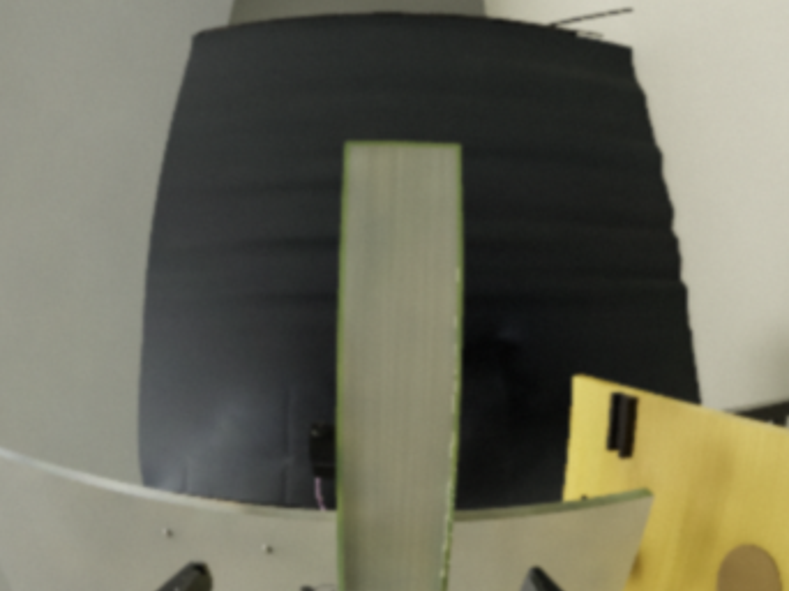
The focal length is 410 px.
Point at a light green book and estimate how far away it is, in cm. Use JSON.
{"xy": [425, 264], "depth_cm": 13.8}
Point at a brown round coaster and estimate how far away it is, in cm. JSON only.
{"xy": [737, 585], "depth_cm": 24.9}
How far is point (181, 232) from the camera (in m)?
1.34
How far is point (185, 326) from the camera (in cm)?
130.7
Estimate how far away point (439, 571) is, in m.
0.13
